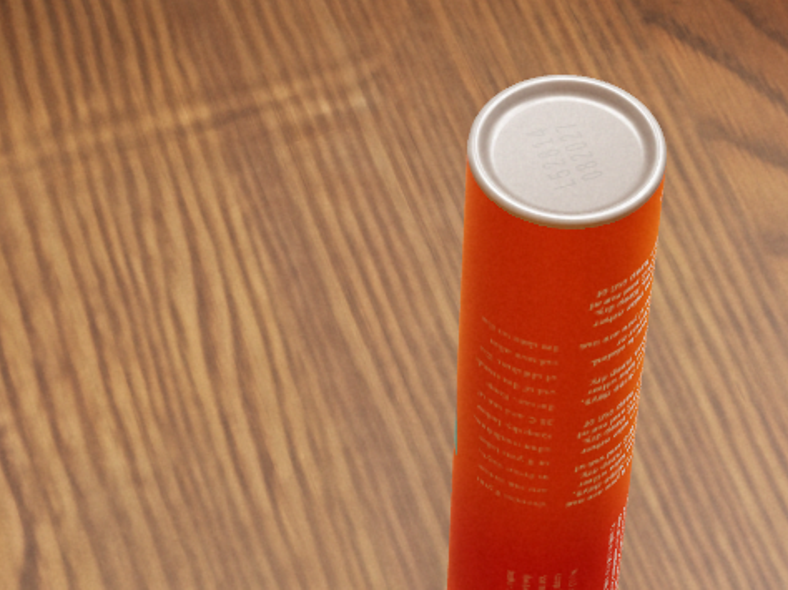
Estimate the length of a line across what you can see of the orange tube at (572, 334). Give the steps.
Real size ≈ 2.8 cm
Edges: (458, 329), (646, 338)
Size in pixels = sqrt((646 - 458)^2 + (338 - 329)^2) = 188 px
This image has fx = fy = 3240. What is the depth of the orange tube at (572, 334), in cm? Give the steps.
Distance = focal length * real size / size in pixels = 3240 * 2.8 / 188 = 48.3 cm
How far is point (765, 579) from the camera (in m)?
0.568
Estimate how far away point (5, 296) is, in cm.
60.4
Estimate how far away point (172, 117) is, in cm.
63.6
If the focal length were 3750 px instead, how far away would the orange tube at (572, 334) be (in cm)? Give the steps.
Distance = focal length * real size / size in pixels = 3750 * 2.8 / 188 = 55.9 cm
